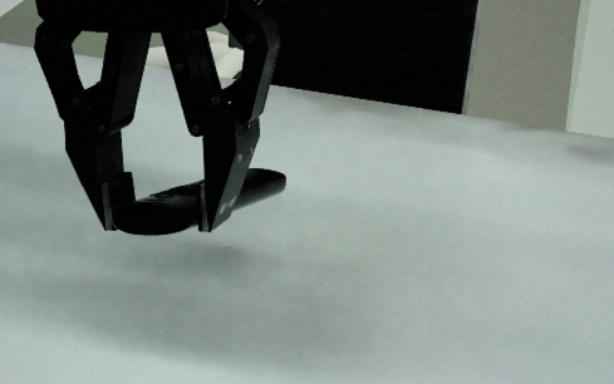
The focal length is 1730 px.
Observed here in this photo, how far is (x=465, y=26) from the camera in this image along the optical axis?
119.8 cm

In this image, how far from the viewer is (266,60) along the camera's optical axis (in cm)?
71.9

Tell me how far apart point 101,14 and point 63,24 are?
0.018 metres

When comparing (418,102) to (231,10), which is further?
(418,102)

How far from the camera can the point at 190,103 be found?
2.367 feet

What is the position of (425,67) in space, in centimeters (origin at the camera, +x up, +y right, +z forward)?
(8.7, 8.2, 120.9)

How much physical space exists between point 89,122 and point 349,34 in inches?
19.61

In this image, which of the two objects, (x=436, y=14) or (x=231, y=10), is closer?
(x=231, y=10)

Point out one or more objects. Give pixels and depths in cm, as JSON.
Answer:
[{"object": "black remote control", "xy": [175, 213], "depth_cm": 72.5}]

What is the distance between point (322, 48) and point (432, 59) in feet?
0.256

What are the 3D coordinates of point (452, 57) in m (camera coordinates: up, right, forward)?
(0.094, 0.101, 1.204)

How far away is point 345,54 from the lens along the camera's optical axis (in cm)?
121.6

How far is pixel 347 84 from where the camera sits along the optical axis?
1.223m

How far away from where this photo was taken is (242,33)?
715 millimetres

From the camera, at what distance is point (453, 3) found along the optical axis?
119.1 cm

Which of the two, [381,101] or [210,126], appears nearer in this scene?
[210,126]

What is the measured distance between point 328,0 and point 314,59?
4.4cm

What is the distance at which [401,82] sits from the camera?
1.216m
